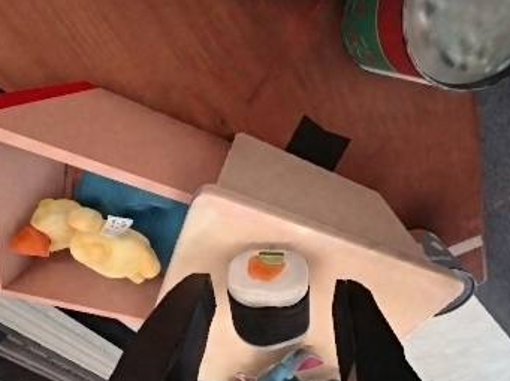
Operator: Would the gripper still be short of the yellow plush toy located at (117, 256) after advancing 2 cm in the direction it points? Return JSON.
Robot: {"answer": true}
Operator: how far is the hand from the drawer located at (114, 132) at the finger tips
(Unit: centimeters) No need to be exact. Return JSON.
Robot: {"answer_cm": 11}
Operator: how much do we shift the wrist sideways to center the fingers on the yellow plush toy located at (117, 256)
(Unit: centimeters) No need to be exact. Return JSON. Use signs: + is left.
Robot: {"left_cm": 9}
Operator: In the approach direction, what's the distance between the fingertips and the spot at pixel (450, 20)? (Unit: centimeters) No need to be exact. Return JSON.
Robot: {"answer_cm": 4}
